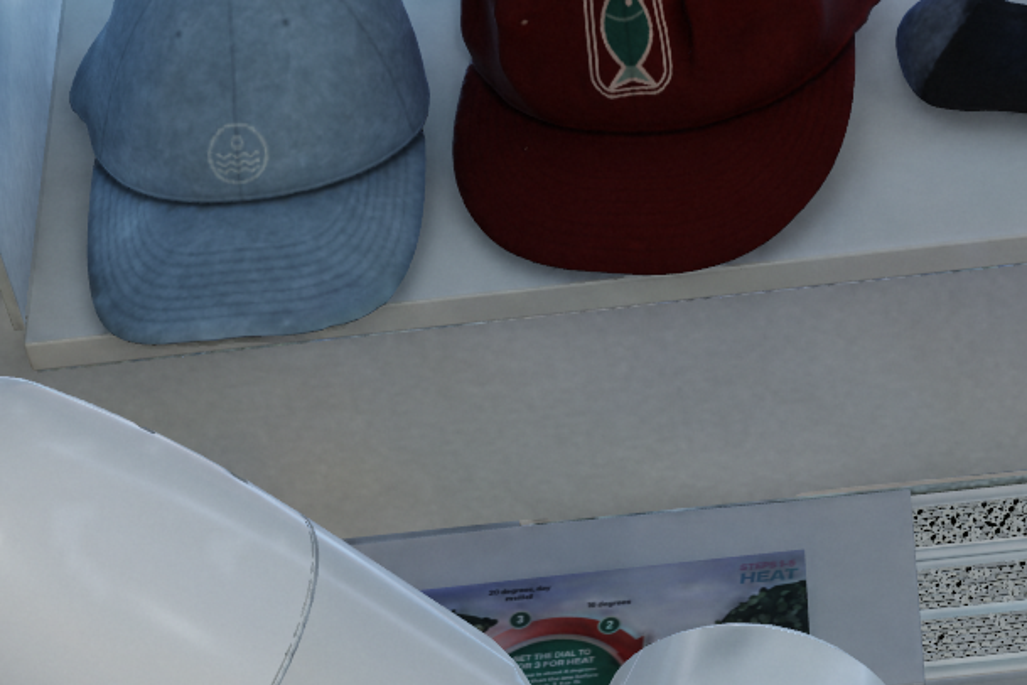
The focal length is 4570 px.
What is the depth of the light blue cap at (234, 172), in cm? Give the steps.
Real size: about 15.9 cm
Edges: (93, 172), (424, 172)
Size in the image = 424 - 93 = 331 px
Depth = focal length * real size / size in the image = 4570 * 15.9 / 331 = 219.5 cm
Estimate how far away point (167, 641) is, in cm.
117.9
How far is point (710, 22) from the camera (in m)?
2.074
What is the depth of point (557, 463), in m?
2.176
